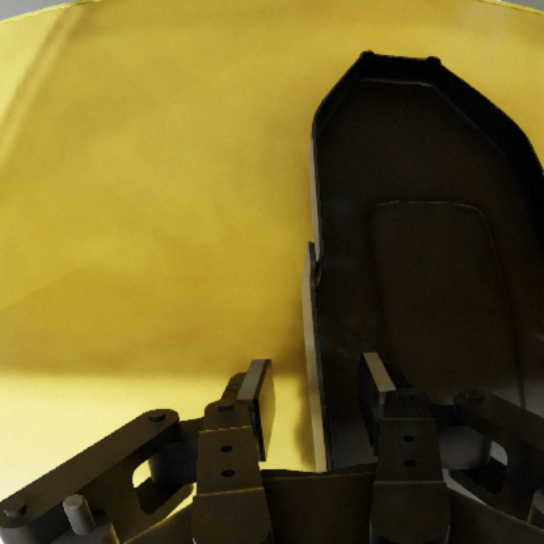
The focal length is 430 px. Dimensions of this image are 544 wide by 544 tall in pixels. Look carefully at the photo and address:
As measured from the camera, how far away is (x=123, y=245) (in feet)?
0.723

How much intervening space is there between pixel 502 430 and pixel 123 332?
0.170 m

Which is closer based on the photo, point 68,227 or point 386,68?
point 68,227

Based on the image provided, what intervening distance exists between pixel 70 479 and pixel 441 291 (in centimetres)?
17.4

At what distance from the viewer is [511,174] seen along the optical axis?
22.0 cm

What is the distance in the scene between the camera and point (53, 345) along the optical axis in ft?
0.646

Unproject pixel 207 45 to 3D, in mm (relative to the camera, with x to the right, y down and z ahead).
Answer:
(-52, -173, 297)

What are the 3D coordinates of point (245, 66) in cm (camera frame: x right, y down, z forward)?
(-2.1, -14.7, 28.3)

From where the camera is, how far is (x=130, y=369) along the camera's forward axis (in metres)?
0.191

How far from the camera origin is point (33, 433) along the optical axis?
0.177 m

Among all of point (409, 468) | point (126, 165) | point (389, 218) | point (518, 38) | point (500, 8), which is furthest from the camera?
point (500, 8)

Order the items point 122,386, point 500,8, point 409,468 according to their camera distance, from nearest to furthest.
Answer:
point 409,468 → point 122,386 → point 500,8

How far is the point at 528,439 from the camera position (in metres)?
0.077

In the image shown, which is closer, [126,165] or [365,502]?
[365,502]

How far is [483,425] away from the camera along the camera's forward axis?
90 mm

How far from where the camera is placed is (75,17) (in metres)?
0.335

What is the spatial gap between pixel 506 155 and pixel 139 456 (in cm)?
24.4

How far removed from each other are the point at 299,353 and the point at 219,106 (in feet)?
0.549

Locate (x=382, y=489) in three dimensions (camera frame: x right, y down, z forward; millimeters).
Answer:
(17, 35, 61)

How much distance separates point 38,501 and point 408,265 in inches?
7.11

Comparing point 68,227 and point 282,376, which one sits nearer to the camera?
point 282,376

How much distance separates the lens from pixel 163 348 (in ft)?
0.642

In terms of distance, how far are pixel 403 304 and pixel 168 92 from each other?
0.208m
